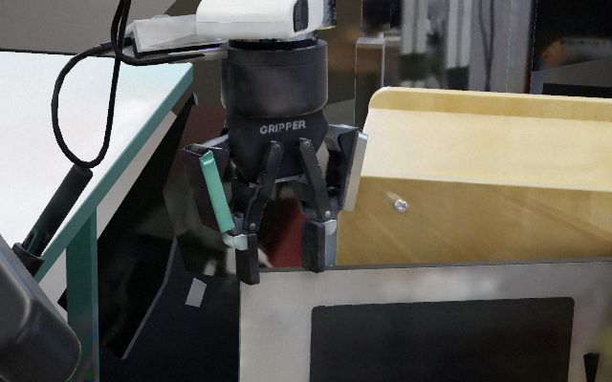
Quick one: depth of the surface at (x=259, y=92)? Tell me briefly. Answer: 1.08 m or so.
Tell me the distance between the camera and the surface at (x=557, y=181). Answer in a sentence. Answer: The depth is 1.31 m.
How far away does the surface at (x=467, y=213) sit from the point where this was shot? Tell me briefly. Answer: 1.25 m from the camera.
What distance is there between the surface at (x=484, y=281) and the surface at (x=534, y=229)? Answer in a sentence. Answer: My estimate is 0.07 m.
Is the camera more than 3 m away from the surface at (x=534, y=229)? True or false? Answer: false
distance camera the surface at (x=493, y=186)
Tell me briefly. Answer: 1.24 m from the camera.
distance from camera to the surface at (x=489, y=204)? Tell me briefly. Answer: Approximately 1.25 m.
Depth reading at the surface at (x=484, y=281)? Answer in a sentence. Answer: That's 1.22 m.
